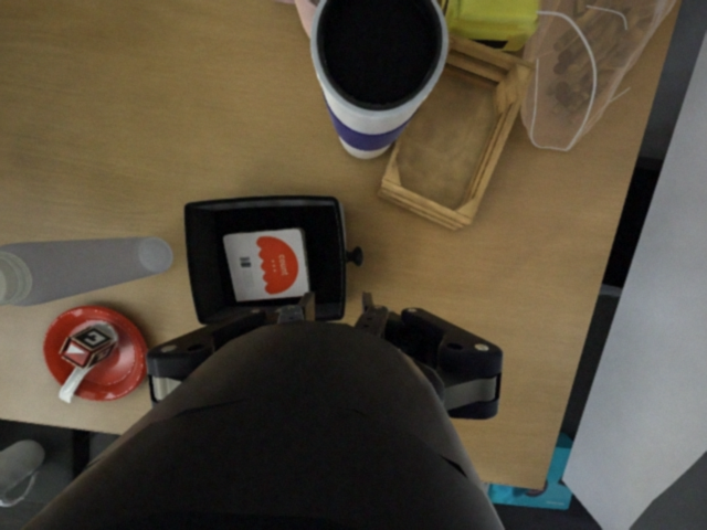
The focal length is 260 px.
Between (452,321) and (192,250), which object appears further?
(452,321)

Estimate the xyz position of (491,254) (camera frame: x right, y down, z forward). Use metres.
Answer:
(0.183, -0.014, 0.352)

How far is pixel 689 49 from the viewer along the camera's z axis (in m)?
0.497

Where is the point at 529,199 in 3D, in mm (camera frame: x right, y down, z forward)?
(228, -85, 342)

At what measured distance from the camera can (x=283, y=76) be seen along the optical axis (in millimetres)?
321

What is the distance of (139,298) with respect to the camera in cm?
35.8

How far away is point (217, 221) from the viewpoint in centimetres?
34.0

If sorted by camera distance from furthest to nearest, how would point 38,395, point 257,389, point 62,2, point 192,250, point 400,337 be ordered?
point 38,395 → point 62,2 → point 192,250 → point 400,337 → point 257,389

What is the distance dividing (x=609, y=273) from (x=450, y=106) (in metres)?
1.200

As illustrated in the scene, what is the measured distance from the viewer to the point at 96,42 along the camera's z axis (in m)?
0.316

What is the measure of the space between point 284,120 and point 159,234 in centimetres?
21.9

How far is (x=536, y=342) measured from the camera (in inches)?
14.52

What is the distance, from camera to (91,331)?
333 mm

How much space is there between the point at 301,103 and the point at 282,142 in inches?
2.07

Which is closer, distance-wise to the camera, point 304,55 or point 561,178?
point 304,55

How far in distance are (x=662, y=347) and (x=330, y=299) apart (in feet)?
1.394

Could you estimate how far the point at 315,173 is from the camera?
33.7 cm
